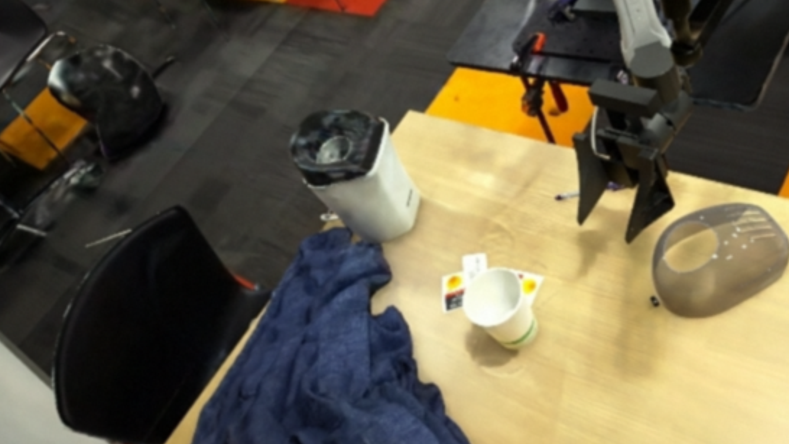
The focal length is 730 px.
What's the range from the camera to the white container at (380, 194)?
Answer:
117.9 cm
What would you say the width of the translucent plastic cover at (752, 272) is?
Answer:
18.4 cm
What's the end-to-end length of the white paper cup at (515, 316)?
Answer:
12.1 cm
How much is the width of the white container at (380, 194)?
Answer:
15.0 cm
Determine the physical width of the white paper cup at (515, 316).
Answer:
8.2 cm
Estimate depth: the white paper cup at (515, 316).
Answer:
98.3 cm
